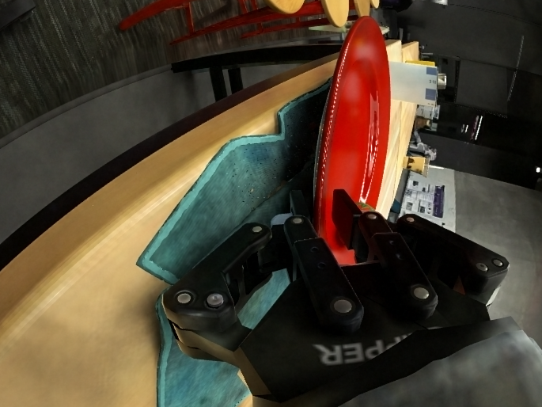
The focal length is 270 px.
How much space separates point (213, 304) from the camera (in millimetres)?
75

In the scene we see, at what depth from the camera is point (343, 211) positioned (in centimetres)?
14.6

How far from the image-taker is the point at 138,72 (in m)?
0.948

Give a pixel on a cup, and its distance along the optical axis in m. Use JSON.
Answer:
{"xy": [411, 76], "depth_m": 0.357}

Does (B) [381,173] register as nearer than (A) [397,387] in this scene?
No

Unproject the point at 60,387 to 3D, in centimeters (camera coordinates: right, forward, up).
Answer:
(-7.3, 5.8, -6.5)

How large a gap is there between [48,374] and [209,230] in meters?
0.089

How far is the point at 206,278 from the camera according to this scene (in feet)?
0.282

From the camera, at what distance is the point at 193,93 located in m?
1.234

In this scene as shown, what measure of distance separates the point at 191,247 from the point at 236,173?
4.0 cm

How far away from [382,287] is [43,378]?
0.119 meters

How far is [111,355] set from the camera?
7.8cm

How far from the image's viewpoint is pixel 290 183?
166 mm

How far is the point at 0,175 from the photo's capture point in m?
0.574

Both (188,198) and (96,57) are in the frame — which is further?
(96,57)

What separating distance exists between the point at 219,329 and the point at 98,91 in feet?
3.565

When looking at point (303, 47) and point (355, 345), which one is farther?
point (303, 47)

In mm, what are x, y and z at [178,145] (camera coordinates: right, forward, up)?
(-45, 123, 28)
